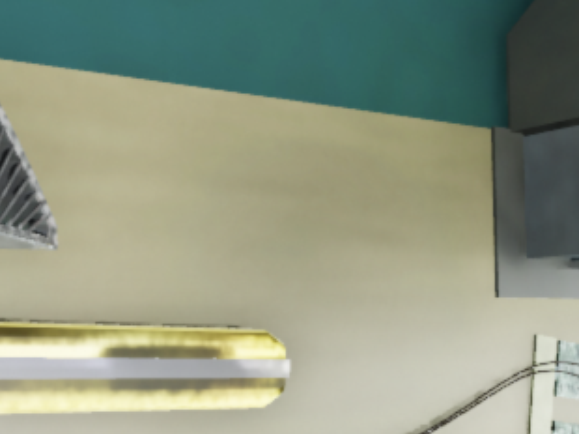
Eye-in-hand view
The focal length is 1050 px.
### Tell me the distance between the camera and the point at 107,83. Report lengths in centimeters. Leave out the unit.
25.0

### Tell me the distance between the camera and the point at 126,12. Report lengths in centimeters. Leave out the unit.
25.8

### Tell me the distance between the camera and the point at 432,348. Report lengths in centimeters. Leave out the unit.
29.9

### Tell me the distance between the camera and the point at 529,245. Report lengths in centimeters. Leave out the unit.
32.0

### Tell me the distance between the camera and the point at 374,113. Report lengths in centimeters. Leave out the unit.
29.5

